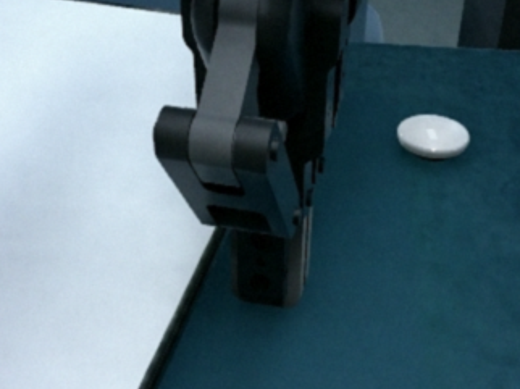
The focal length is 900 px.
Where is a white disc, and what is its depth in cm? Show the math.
Pixel: (415, 138)
Opposite edges: (398, 138), (469, 138)
Span in the image = 469 - 398 = 71 px
Real span ~ 2.9 cm
Distance from the camera = focal length * real span / span in the image = 900 * 2.9 / 71 = 36.8 cm
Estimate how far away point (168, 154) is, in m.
0.19
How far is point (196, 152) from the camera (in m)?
0.19
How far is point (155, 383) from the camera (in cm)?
24.7
